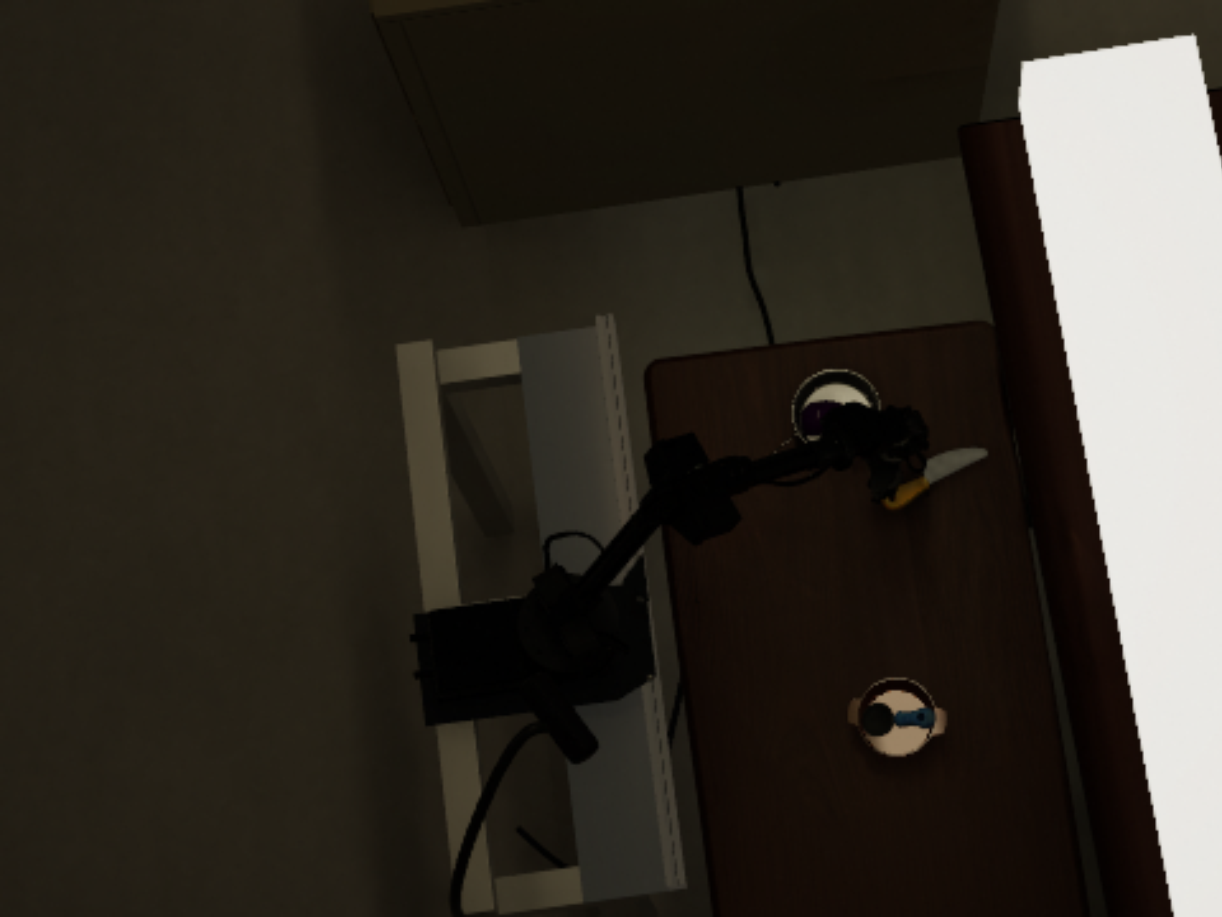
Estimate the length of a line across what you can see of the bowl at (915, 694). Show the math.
Physical size ≈ 8.8 cm
Edges: (872, 685), (922, 748)
Size in the image = √((922 − 872)² + (748 − 685)²) = 80 px
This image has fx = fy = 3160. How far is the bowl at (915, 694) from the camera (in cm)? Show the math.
Distance from the camera = focal length × physical size / size in the image = 3160 × 8.8 / 80 = 347.6 cm
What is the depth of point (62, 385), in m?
4.230
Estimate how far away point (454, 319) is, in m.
4.238
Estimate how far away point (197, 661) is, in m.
4.126
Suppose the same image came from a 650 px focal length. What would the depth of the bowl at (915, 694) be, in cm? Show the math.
Distance from the camera = focal length × physical size / size in the image = 650 × 8.8 / 80 = 71.5 cm
